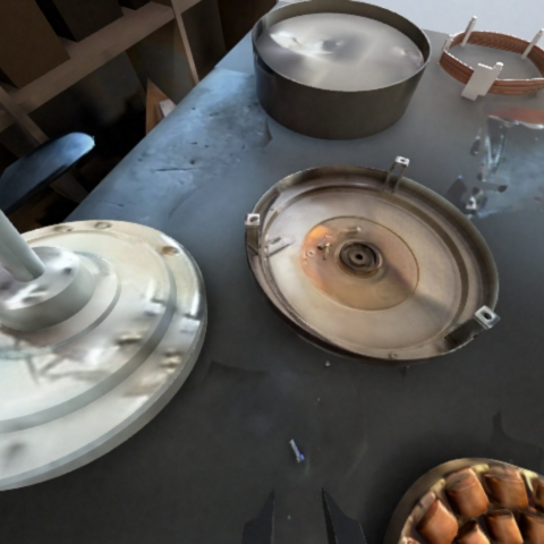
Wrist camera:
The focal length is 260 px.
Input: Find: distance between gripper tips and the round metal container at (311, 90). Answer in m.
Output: ~0.352 metres
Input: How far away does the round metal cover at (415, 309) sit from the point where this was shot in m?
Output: ~0.215 metres
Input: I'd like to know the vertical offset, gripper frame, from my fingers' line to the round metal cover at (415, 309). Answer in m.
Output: up 0.104 metres
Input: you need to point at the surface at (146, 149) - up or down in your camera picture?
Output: up
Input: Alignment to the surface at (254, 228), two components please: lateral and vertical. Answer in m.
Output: left 0.031 metres / up 0.165 metres
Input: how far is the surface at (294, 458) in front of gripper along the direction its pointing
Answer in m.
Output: ~0.039 metres
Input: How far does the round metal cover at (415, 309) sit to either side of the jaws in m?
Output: right 0.099 metres
